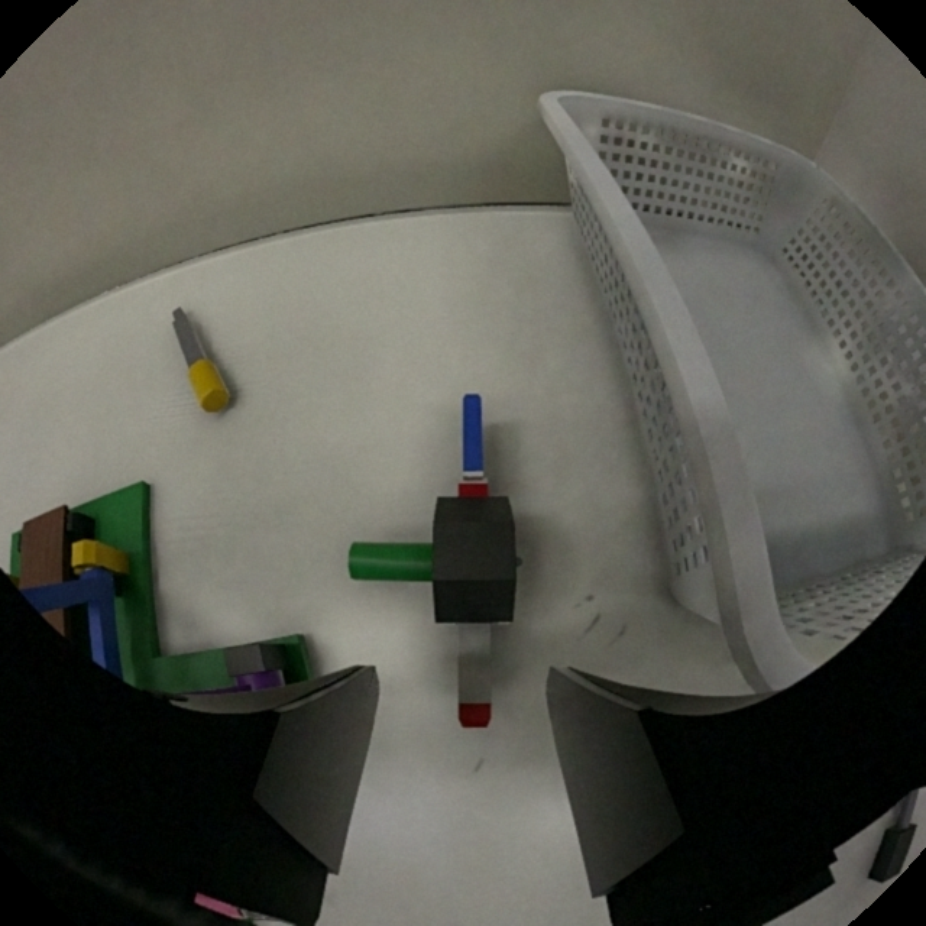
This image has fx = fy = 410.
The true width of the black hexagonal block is 0.028 metres.
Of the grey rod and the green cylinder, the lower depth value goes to the green cylinder.
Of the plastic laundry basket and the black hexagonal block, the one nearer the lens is the black hexagonal block.
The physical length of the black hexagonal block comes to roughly 0.047 metres.
